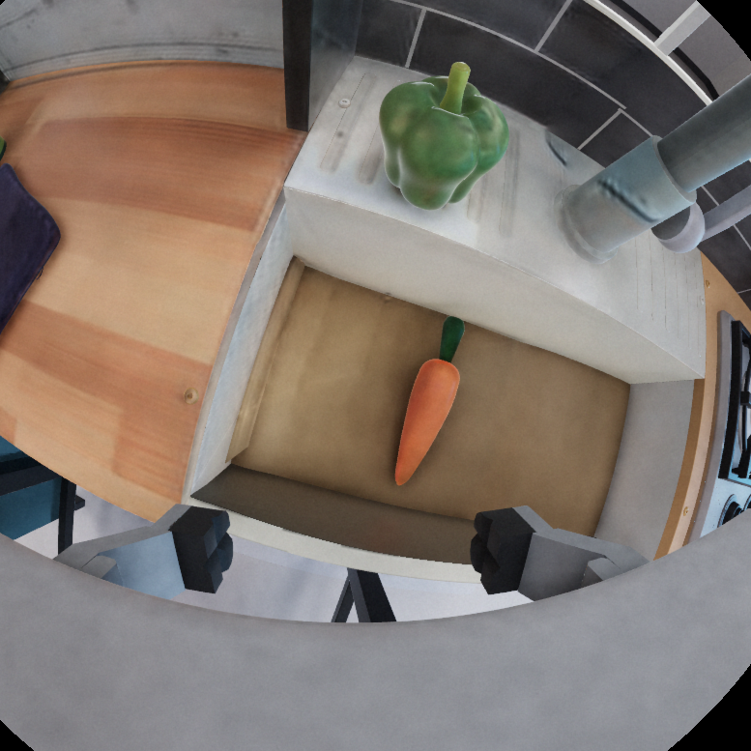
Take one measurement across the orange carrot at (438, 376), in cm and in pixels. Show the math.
Physical span ≈ 11.9 cm
Edges: (403, 484), (458, 318)
Apparent span = √((458 − 403)² + (484 − 318)²) = 175 px
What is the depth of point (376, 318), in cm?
24.8
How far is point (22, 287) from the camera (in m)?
0.117
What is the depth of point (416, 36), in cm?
13.0
